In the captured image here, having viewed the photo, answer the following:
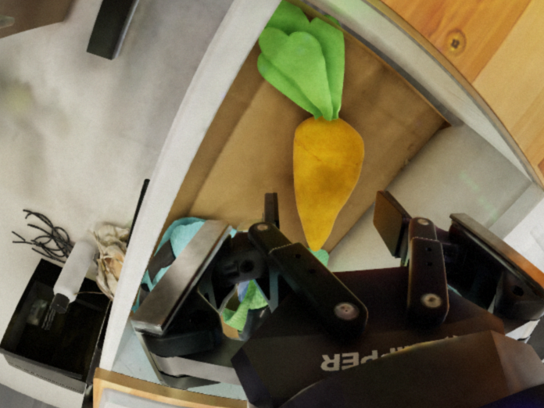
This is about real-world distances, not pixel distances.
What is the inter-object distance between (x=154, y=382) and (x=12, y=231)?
0.960m

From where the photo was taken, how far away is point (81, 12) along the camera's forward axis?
476 mm

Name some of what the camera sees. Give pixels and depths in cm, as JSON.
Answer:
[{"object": "light grey cylinder", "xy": [73, 274], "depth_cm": 75.4}, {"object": "carrot plushie", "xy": [308, 71], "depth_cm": 14.2}, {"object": "black cables", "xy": [40, 243], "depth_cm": 85.1}]

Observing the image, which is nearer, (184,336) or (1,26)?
(184,336)

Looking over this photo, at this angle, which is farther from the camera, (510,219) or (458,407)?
(510,219)

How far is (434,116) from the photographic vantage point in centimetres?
18.9

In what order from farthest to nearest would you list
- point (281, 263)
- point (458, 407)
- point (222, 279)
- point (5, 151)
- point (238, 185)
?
1. point (5, 151)
2. point (238, 185)
3. point (222, 279)
4. point (281, 263)
5. point (458, 407)

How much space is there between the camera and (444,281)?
79 millimetres

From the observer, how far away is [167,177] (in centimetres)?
11.0

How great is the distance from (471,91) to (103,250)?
2.983ft

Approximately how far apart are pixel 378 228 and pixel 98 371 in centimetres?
27.2

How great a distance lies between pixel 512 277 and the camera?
0.272 ft

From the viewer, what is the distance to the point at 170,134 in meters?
0.100

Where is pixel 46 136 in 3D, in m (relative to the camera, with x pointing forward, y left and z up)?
(0.638, 0.592, 0.191)

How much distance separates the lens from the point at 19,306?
2.393 feet

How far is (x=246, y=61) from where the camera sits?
0.484 feet

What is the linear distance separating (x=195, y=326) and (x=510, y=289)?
0.101m

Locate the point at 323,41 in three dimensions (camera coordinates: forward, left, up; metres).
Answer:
(0.139, -0.026, 0.083)
